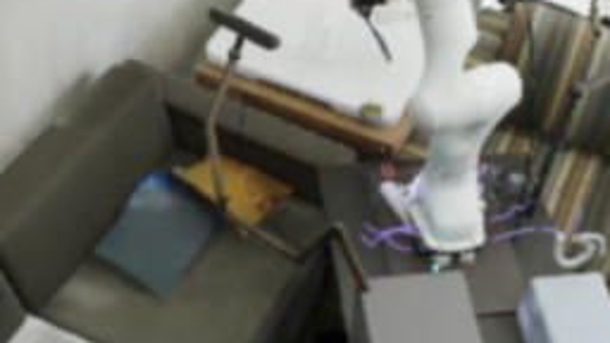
Behind the point at (542, 177), at a greater camera distance, sits the blue cushion at (160, 215), by 1 ft.
The grey box at (432, 315) is at a depth of 5 ft.
The camera's distance to the point at (53, 53) is greater than its distance to the pale blue-white container at (565, 322) by 2 ft.
From the lens, the point at (65, 8) is about 8 ft away.
The distance from the camera to the point at (251, 15) is 9 ft.
The photo places the point at (589, 186) at a depth of 9 ft.
Straight-line distance, the point at (65, 8) to the pale blue-white container at (565, 322): 5 ft.
